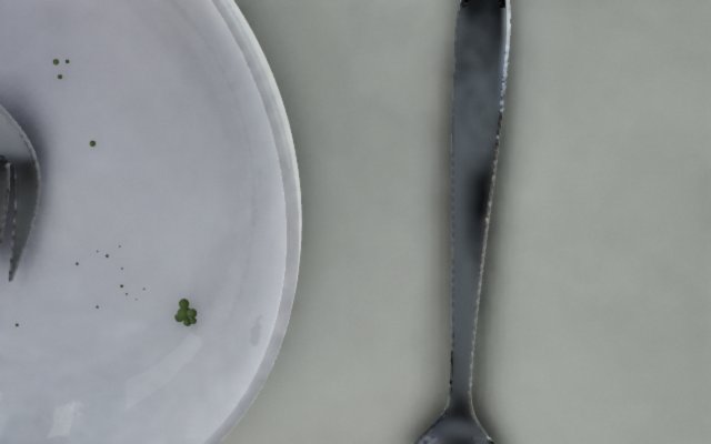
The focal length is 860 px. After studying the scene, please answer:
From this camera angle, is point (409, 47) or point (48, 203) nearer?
point (409, 47)

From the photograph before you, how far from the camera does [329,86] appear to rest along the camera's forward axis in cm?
23.5

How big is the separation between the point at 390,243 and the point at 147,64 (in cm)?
8.4

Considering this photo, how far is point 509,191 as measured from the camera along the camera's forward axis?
23.1cm

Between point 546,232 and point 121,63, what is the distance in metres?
0.126

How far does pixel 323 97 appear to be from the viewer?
0.236 meters

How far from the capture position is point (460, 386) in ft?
0.792

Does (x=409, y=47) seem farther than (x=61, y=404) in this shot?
No

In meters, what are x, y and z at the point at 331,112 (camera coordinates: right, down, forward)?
(-0.007, -0.030, 0.237)

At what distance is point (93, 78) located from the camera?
242mm

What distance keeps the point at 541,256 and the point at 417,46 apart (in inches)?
2.62

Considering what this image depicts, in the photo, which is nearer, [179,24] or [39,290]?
[179,24]

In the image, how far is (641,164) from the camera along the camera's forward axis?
221 mm

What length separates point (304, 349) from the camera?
26.2 centimetres

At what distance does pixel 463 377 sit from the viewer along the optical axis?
240 mm

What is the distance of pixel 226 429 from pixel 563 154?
0.111 meters

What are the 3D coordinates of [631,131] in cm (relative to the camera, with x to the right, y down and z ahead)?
(7.0, -2.3, 21.9)

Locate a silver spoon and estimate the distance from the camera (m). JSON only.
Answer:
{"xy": [473, 79], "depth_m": 0.221}
